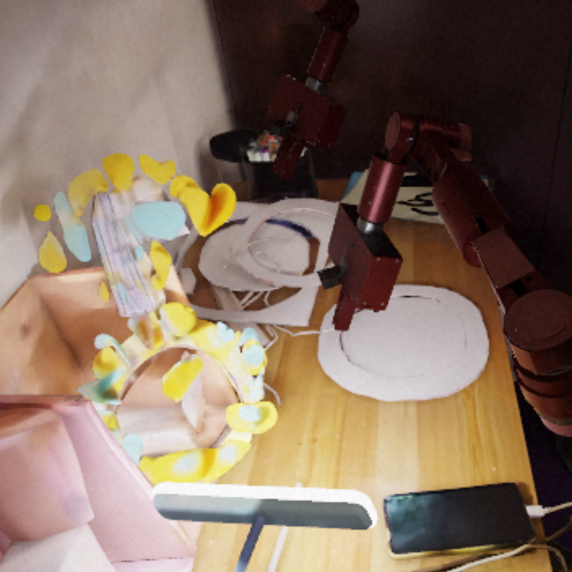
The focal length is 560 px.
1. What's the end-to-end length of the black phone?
16.4 cm
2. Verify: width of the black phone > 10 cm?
nope
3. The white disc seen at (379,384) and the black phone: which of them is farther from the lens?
the white disc
